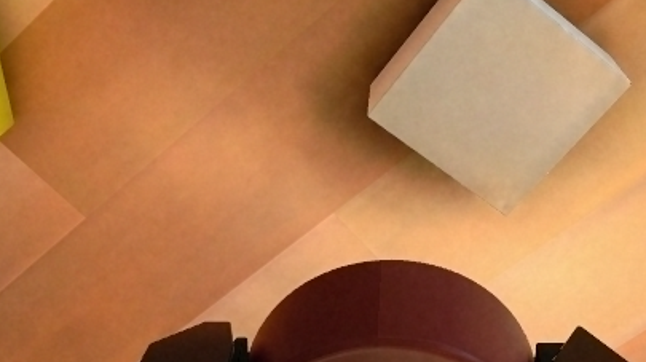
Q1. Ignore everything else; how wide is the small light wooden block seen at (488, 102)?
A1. About 3.1 cm.

